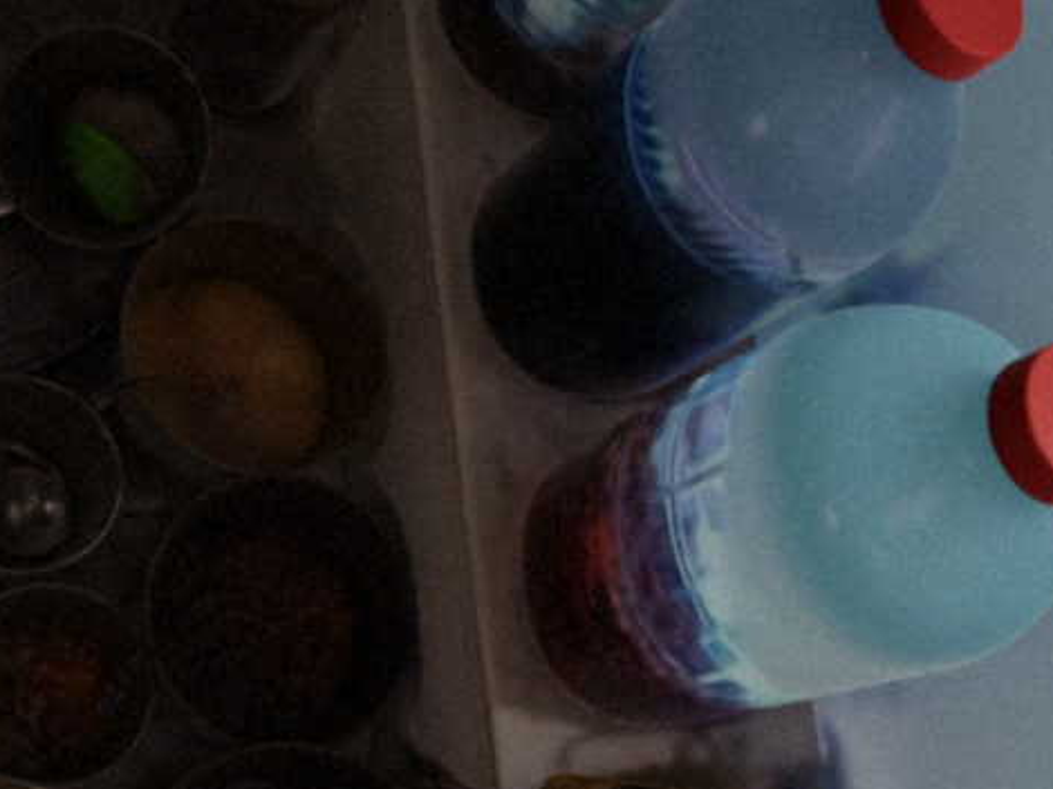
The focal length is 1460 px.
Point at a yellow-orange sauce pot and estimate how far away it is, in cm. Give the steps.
Position in the image: (303, 395)
Edge pixels: (112, 367), (378, 325)
Apparent size = √((378 - 112)² + (367 - 325)²) = 269 px
Real size ≈ 19.5 cm
Depth = focal length · real size / apparent size = 1460 · 19.5 / 269 = 105.8 cm
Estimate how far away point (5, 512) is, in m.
1.04
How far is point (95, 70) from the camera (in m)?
1.05
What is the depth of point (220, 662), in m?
1.06
